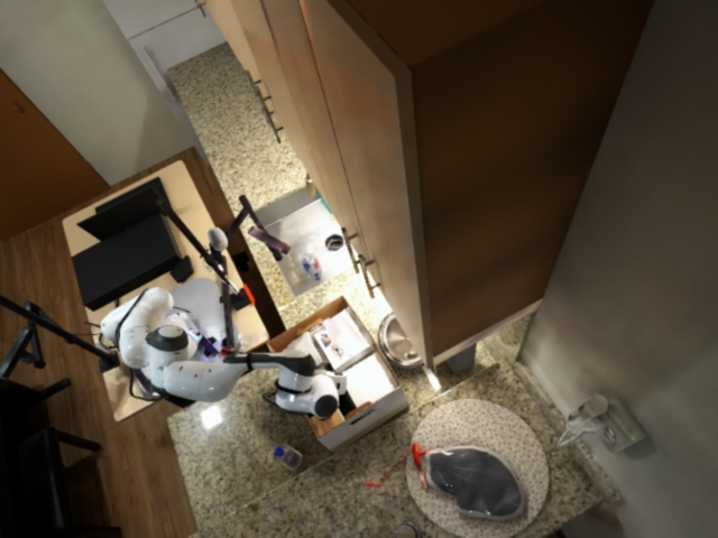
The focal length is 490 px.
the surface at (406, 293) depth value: 38.8 in
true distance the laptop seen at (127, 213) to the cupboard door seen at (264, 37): 57.9 in
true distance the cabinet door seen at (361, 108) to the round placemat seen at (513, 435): 51.3 in
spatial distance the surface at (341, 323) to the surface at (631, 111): 48.1 in
